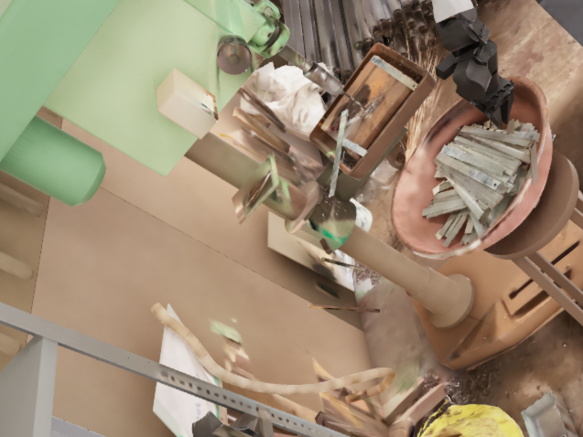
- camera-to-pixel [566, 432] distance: 2.22 m.
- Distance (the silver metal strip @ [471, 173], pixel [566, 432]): 0.85 m.
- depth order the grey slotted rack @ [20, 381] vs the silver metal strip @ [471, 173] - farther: The silver metal strip.
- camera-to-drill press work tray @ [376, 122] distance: 2.16 m.
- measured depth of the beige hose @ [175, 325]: 2.06 m.
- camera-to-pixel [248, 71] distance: 2.02 m.
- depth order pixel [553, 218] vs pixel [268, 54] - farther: Pixel [268, 54].
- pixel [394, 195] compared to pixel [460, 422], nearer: Pixel [394, 195].
